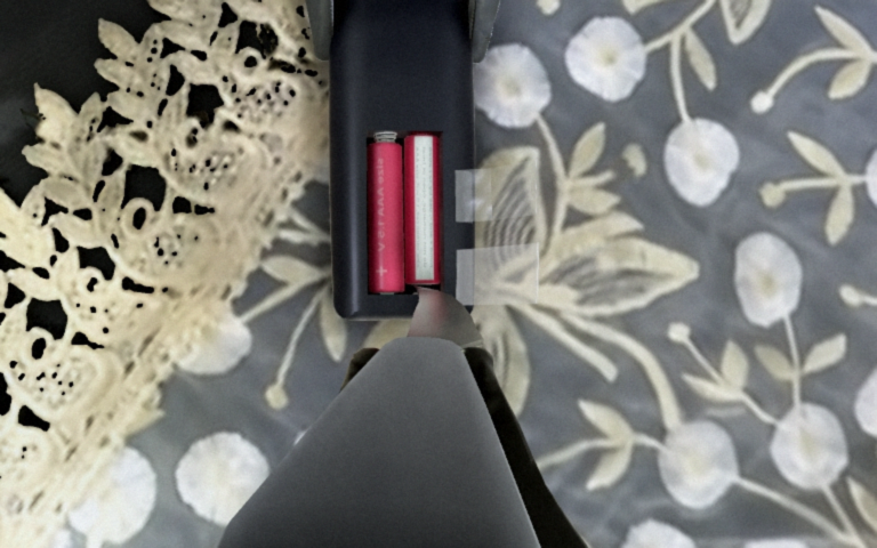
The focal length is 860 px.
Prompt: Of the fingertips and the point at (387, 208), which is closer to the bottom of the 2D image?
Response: The fingertips.

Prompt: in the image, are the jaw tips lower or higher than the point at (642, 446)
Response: Higher.

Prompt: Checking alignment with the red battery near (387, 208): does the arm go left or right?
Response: Left.

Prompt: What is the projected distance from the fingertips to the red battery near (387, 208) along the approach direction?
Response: 10.5 cm.

